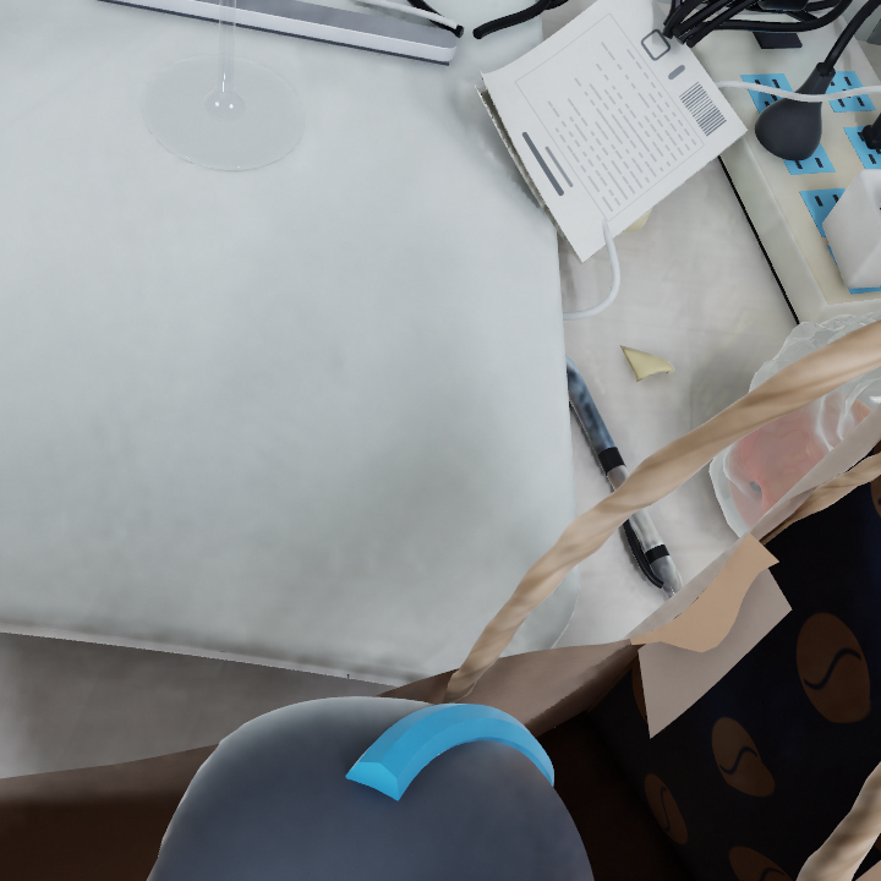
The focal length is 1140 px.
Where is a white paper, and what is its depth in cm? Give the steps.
Pixel: (617, 143)
Opposite edges: (549, 37), (664, 198)
Apparent size = sqrt((664 - 549)^2 + (198 - 37)^2) = 198 px
Real size: about 9.8 cm
Depth = focal length * real size / apparent size = 1140 * 9.8 / 198 = 56.4 cm
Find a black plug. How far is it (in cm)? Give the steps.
Pixel: (777, 129)
Opposite edges: (755, 125), (822, 133)
Apparent size = sqrt((822 - 755)^2 + (133 - 125)^2) = 67 px
Real size: about 3.7 cm
Depth = focal length * real size / apparent size = 1140 * 3.7 / 67 = 63.0 cm
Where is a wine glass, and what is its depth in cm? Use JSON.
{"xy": [209, 114], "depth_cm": 50.4}
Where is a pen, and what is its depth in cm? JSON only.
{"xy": [611, 452], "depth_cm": 53.3}
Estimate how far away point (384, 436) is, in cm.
45.2
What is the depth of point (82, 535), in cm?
40.1
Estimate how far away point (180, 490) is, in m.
0.419
